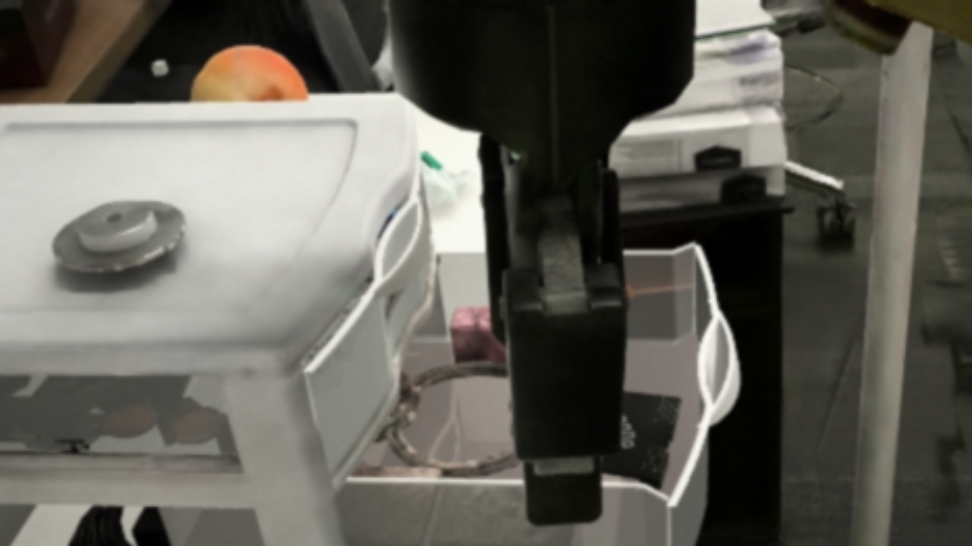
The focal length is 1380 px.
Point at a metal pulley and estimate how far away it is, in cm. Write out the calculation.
Location: (104, 233)
Edge pixels: (54, 236), (182, 236)
Apparent size = 182 - 54 = 128 px
True size ≈ 4.5 cm
Distance = focal length * true size / apparent size = 1380 * 4.5 / 128 = 48.5 cm
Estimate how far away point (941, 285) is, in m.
2.261
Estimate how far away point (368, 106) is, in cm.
55.9
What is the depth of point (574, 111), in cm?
31.1
